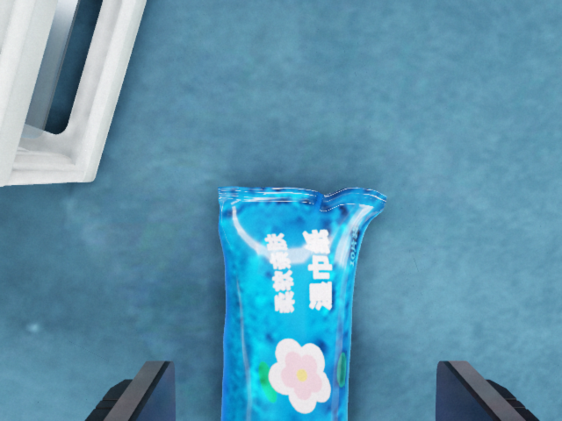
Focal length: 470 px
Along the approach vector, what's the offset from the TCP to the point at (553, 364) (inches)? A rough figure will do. approx. 3 inches
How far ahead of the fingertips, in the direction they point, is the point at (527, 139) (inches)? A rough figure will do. approx. 3 inches
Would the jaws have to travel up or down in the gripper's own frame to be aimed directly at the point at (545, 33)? up
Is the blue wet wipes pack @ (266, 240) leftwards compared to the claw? yes
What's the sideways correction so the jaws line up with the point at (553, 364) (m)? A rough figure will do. right: 0.11 metres
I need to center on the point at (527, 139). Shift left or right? right
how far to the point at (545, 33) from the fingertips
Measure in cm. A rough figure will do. approx. 17 centimetres
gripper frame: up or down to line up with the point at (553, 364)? down
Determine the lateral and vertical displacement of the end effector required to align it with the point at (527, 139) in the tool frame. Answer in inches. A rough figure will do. right: 4 inches / up: 3 inches
